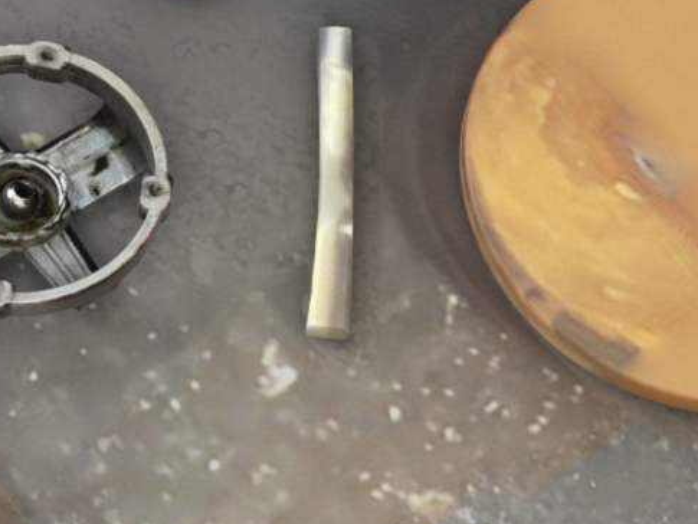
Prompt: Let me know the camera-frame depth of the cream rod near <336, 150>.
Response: 1155 millimetres.

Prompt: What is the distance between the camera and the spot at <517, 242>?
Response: 1142 millimetres.

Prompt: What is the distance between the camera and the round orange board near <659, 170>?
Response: 1162 millimetres.

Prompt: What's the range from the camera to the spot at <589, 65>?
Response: 1181 millimetres.

